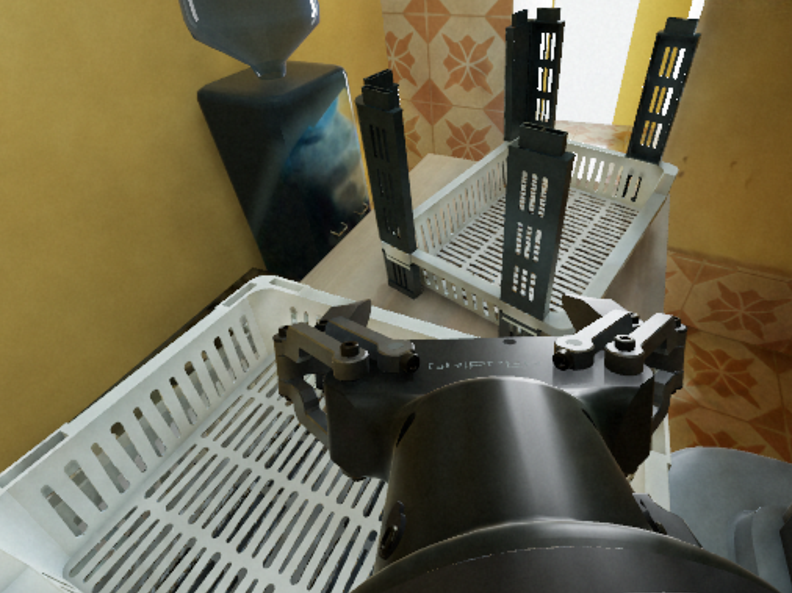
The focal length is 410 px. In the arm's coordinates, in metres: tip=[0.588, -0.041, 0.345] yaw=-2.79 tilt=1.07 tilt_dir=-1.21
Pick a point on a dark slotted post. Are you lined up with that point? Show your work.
Dark slotted post: pixel (553, 163)
Where the gripper would land if lowered vertically: (466, 490)
Offset right in the picture ≈ 0.080 m
Offset up in the picture ≈ 0.139 m
Picture right, in the arm's axes = (cos(yaw), sin(yaw)) = (cos(-2.79), sin(-2.79)) = (-0.939, -0.344)
Picture up, in the arm's axes = (-sin(yaw), cos(yaw)) = (0.344, -0.939)
Move = offset right × picture right + offset up × picture up = 0.080 × (-0.939, -0.344) + 0.139 × (0.344, -0.939) = (-0.027, -0.158) m
Target = tip + move = (0.588, -0.041) + (-0.027, -0.158) = (0.561, -0.199) m
Distance to move = √((-0.027)² + (-0.158)²) = 0.160 m
Lined up (within 0.02 m)? 0.160 ≥ 0.02, so no
